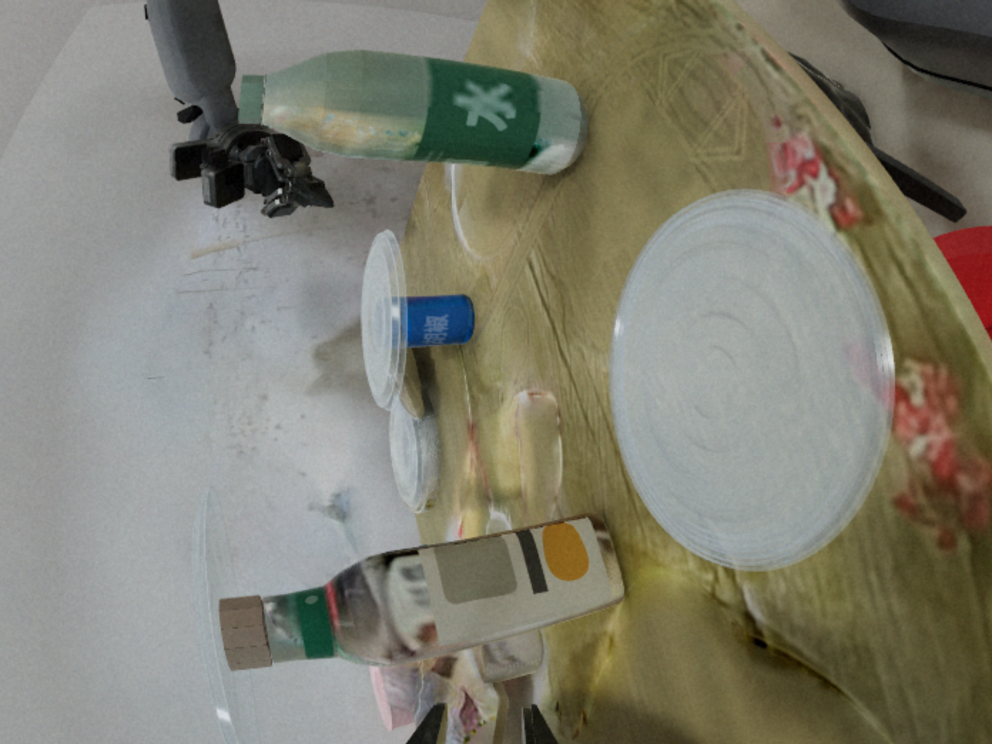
> you're the gripper. is the green water bottle at (x=329, y=106) less than 20 cm from your fingertips? Return a boolean.
false
> you're the gripper. is the sauce bottle at (x=520, y=599) less than 20 cm from your fingertips? Return a boolean.
true
> you're the gripper. is the surface at (x=550, y=119) less than 10 cm from your fingertips? Return a boolean.
false
> you're the gripper. is the surface at (x=522, y=83) less than 10 cm from your fingertips? Return a boolean.
false
> you're the gripper. is the surface at (x=559, y=100) less than 10 cm from your fingertips? Return a boolean.
false
